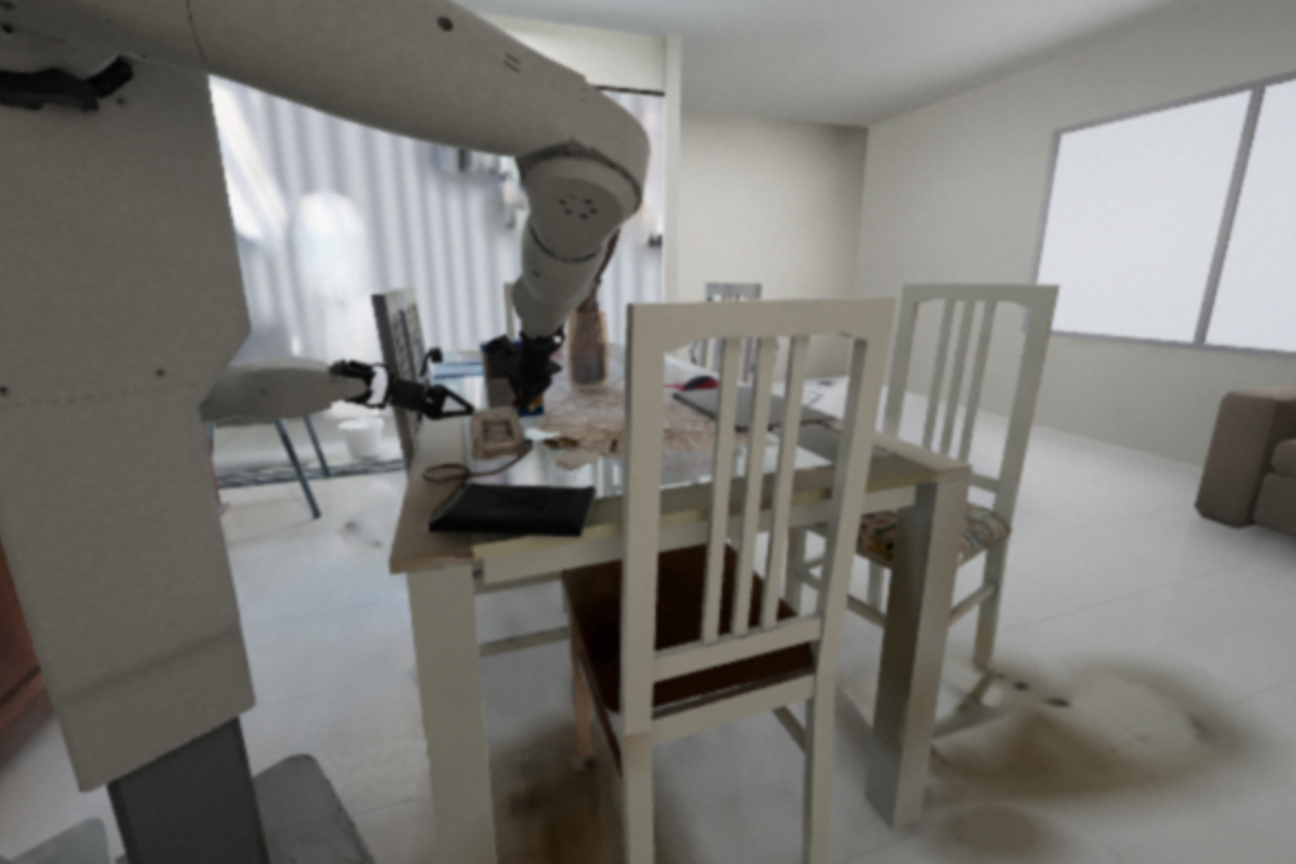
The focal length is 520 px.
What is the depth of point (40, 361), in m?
0.47
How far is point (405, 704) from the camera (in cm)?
143.7
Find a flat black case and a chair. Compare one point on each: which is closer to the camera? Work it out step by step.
Flat black case: pixel (537, 517), depth: about 71.0 cm
Chair: pixel (670, 603), depth: about 100.5 cm
Compare the depths: 71.0 < 100.5
Closer: flat black case
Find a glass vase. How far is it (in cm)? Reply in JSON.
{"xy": [579, 339], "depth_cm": 153.5}
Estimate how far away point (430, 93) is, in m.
0.39
